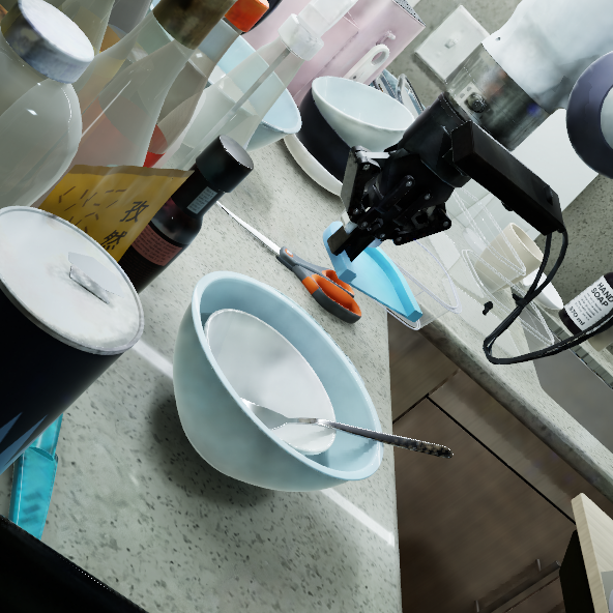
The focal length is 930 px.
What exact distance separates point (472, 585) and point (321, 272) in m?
0.75

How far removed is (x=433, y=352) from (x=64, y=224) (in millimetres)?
916

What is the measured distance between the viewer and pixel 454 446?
139.4 centimetres

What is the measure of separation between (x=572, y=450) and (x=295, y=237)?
0.56 metres

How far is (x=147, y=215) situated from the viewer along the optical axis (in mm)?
553

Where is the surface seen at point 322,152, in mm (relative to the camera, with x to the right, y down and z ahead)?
(21, -204, 1231)

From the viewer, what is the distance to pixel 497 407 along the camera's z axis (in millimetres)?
1355

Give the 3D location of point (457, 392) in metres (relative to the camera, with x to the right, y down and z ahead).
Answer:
(0.219, 0.126, 1.347)

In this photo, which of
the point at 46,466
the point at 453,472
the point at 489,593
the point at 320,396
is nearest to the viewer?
the point at 46,466

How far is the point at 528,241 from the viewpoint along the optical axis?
1625 mm

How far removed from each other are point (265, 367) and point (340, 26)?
27.56 inches

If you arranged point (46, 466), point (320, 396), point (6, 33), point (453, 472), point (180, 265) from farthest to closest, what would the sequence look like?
point (453, 472) → point (180, 265) → point (320, 396) → point (46, 466) → point (6, 33)

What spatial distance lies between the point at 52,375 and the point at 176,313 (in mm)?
360

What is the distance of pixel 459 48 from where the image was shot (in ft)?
5.55

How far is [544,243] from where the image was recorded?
1876mm

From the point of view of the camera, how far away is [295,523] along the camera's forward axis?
2.270ft

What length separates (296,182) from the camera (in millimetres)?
1218

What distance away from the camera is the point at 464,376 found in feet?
4.37

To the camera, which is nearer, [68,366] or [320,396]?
[68,366]

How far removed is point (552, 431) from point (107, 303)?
101.9cm

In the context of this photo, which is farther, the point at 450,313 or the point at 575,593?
the point at 450,313

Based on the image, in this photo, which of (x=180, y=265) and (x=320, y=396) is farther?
(x=180, y=265)

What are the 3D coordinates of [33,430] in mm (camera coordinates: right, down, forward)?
(-129, 59, 440)
